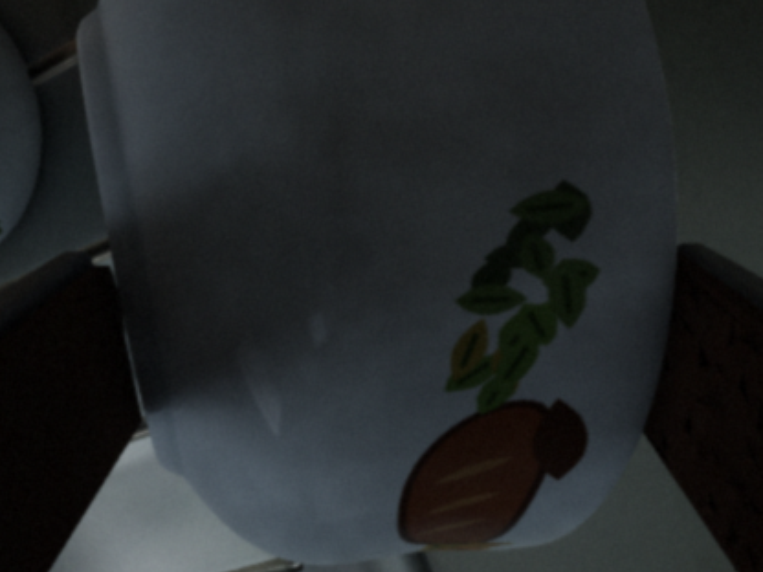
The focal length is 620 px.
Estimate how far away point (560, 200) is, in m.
0.07
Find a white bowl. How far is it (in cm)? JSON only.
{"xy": [444, 123], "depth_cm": 6.9}
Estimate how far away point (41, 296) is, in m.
0.07
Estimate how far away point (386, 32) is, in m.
0.07
